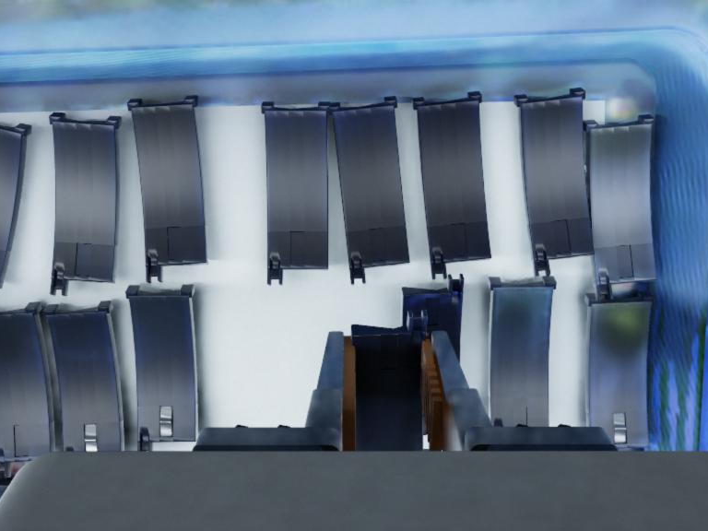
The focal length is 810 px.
Is pixel 138,147 less than 10 cm from the camera? nope
Say the depth of pixel 199,217. Give it in cm. roughly 26 cm
Is the separation between pixel 619,383 and the camera under 20 cm? nope
camera to pixel 490,66 distance pls
Give it in cm. roughly 26 cm
